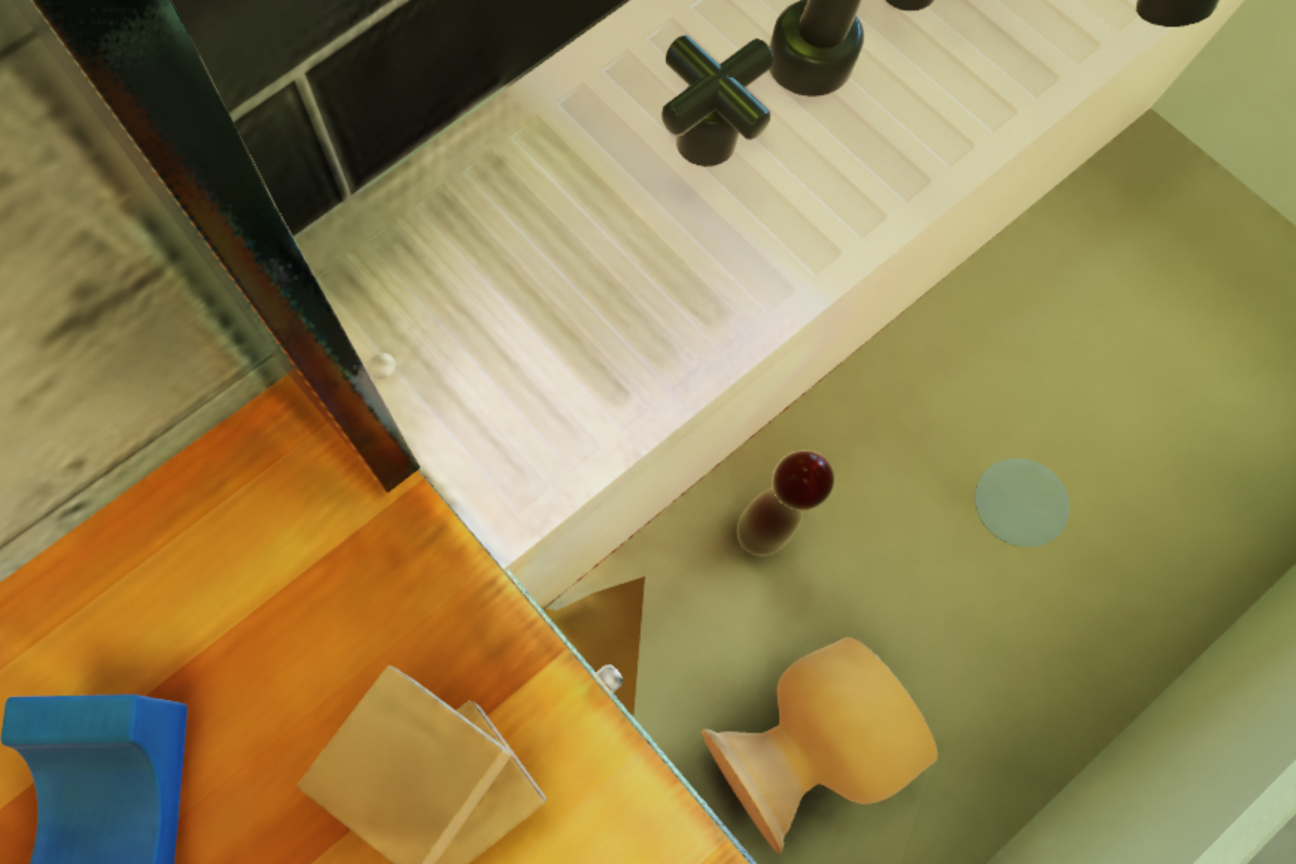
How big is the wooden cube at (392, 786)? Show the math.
Physical size ~ 3.0 cm
Edges: (357, 835), (452, 708)
Apparent size = sqrt((452 - 357)**2 + (835 - 708)**2) = 159 px
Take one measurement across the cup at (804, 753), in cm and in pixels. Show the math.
Physical size ~ 6.0 cm
Edges: (737, 796), (905, 689)
Apparent size = sqrt((905 - 737)**2 + (796 - 689)**2) = 199 px
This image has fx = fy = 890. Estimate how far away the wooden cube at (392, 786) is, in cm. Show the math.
Distance from the camera = focal length * physical size / apparent size = 890 * 3.0 / 159 = 16.8 cm
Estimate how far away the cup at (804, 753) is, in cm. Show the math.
Distance from the camera = focal length * physical size / apparent size = 890 * 6.0 / 199 = 26.8 cm
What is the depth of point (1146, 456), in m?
0.33
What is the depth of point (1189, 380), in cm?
33.9
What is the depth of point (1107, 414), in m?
0.34
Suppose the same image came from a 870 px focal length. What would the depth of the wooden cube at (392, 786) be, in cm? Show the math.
Distance from the camera = focal length * physical size / apparent size = 870 * 3.0 / 159 = 16.4 cm
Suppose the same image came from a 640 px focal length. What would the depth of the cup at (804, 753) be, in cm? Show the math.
Distance from the camera = focal length * physical size / apparent size = 640 * 6.0 / 199 = 19.3 cm
